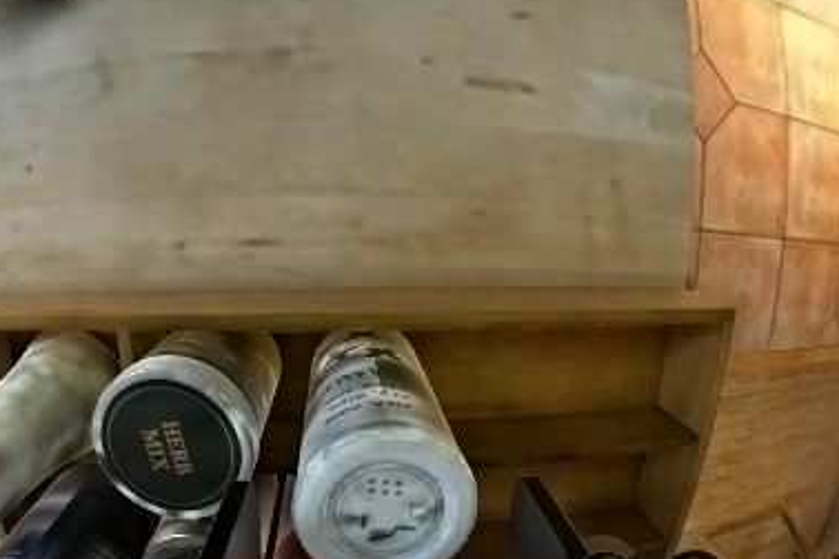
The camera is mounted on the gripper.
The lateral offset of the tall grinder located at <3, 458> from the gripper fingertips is 0.13 m left.
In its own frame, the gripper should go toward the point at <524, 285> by 0.07 m right and 0.04 m up.
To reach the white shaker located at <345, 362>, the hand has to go left.
